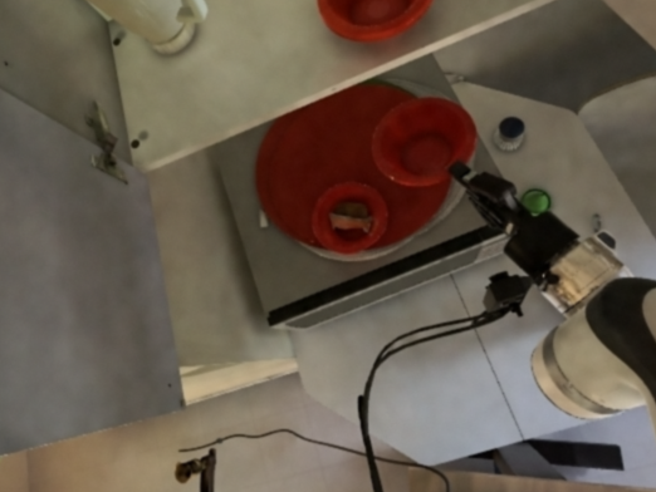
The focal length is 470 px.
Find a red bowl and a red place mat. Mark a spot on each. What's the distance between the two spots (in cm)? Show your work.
Red bowl: at (338, 246), depth ≈ 91.0 cm
Red place mat: at (277, 127), depth ≈ 108.7 cm
Offset in the image plane ≈ 29.0 cm
Depth offset = 108.7 − 91.0 = 17.7 cm
Distance = √(offset in the image plane² + depth offset²) = √(29.0² + 17.7²) = 34.0 cm
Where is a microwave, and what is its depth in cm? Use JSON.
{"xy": [284, 269], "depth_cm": 99.5}
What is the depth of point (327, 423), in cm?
185.0
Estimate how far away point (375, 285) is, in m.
0.936
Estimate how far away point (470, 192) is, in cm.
63.4
